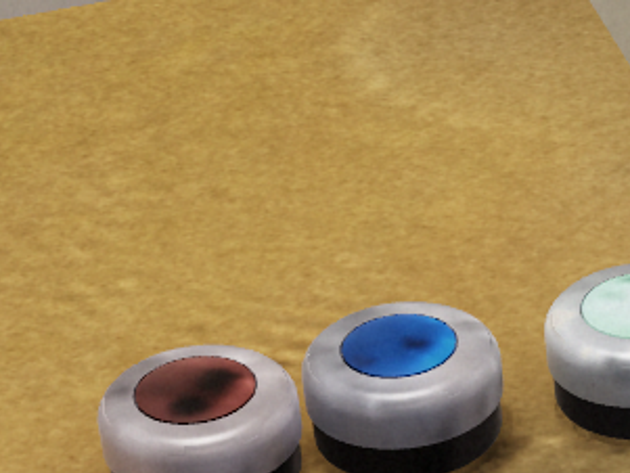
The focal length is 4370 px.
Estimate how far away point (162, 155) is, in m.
1.787
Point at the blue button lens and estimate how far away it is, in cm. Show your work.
Location: (405, 346)
Opposite edges: (343, 355), (454, 337)
Apparent size = √((454 - 343)² + (355 - 337)²) = 112 px
Actual size ≈ 4.1 cm
Distance from the camera = focal length · actual size / apparent size = 4370 · 4.1 / 112 = 160.0 cm
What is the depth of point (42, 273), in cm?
171.9
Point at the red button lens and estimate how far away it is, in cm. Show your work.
Location: (174, 390)
Opposite edges: (136, 390), (254, 390)
Apparent size = 254 - 136 = 118 px
Actual size ≈ 4.3 cm
Distance from the camera = focal length · actual size / apparent size = 4370 · 4.3 / 118 = 159.2 cm
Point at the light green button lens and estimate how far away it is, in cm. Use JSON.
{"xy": [612, 312], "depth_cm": 159.2}
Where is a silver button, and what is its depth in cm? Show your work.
Location: (396, 413)
Opposite edges: (305, 404), (502, 379)
Apparent size = √((502 - 305)² + (404 - 379)²) = 199 px
Actual size ≈ 7.2 cm
Distance from the camera = focal length · actual size / apparent size = 4370 · 7.2 / 199 = 158.1 cm
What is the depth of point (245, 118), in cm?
180.8
